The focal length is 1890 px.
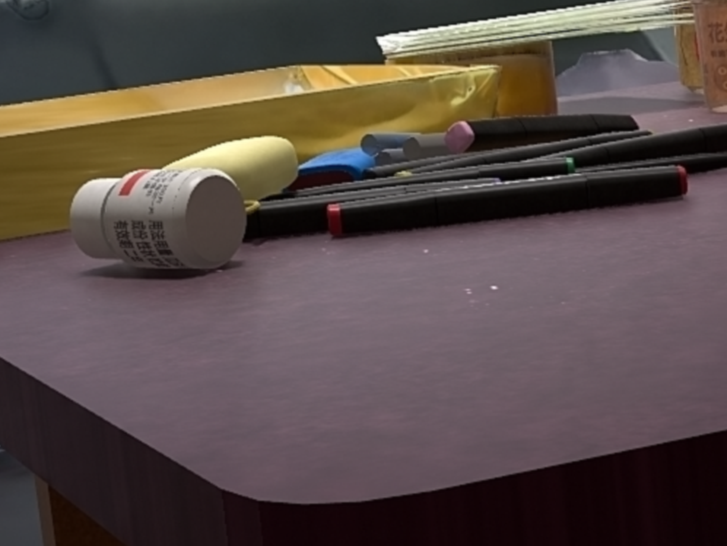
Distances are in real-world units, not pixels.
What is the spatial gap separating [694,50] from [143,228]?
2.076 ft

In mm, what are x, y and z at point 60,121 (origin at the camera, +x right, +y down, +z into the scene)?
(-173, -86, 1075)

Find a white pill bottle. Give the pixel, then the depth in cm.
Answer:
[197, 231], 66.9 cm

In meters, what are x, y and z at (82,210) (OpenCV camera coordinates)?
(-0.104, -0.023, 0.700)

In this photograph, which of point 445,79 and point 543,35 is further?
point 543,35

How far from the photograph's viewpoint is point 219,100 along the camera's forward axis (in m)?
1.121

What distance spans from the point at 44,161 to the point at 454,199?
21.7 cm

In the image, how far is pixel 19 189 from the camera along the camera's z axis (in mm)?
842

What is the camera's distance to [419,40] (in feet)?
3.692

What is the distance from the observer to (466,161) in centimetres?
80.9

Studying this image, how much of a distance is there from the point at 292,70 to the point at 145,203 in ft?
1.575

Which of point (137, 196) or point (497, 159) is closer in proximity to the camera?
point (137, 196)

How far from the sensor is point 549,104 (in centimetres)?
116.5

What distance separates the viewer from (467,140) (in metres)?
0.833

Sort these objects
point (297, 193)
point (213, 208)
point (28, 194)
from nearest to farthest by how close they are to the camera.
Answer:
point (213, 208), point (297, 193), point (28, 194)

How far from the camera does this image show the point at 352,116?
91.9 centimetres

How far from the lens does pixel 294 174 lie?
78.1 cm

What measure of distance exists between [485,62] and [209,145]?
0.986 feet
